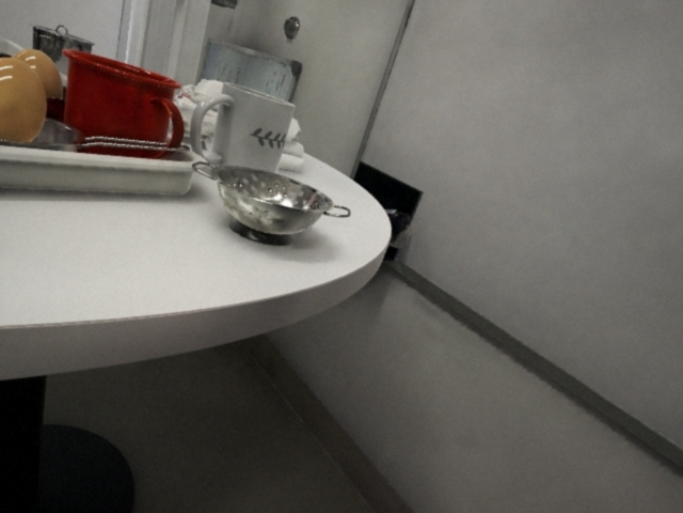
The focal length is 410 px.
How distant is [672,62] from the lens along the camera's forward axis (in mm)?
567

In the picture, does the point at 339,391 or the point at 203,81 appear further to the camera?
the point at 339,391

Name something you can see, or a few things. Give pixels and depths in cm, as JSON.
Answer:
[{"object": "steel colander", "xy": [247, 200], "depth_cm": 29.4}, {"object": "white tray", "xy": [29, 166], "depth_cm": 27.0}, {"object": "white mug", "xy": [244, 123], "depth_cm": 44.0}, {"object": "red mug", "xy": [120, 113], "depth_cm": 33.3}]

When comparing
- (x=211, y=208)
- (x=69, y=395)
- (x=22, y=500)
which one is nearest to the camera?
(x=211, y=208)

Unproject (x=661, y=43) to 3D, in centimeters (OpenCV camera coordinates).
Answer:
(44.7, -29.8, 57.6)

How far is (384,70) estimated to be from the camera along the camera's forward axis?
953 mm

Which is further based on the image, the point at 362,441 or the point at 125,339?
the point at 362,441

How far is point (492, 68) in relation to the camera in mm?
755

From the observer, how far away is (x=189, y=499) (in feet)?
2.83

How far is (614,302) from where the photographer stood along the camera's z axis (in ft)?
2.03

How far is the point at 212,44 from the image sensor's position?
5.058 ft

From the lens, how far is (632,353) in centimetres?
60.2

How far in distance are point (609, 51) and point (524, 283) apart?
1.239 feet

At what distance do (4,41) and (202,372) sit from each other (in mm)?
892

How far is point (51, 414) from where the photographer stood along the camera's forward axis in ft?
3.08

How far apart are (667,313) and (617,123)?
28.4 cm

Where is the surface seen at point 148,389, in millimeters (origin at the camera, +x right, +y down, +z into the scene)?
(-512, 353, 1095)

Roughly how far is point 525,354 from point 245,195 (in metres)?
0.61
